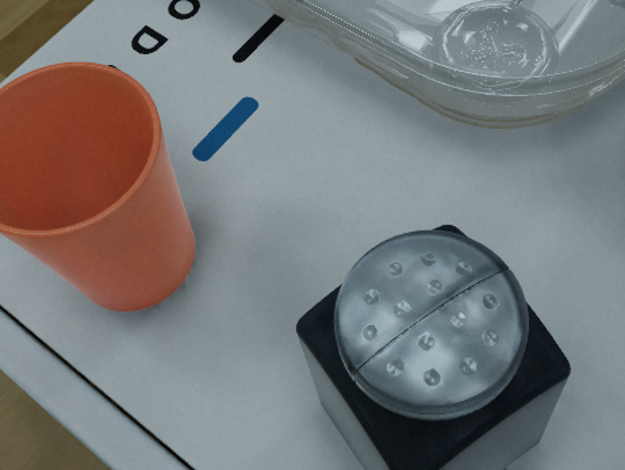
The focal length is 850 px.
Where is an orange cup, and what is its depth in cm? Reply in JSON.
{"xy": [43, 149], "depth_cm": 18.9}
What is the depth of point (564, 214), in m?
0.21
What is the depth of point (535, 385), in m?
0.14
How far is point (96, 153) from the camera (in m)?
0.20
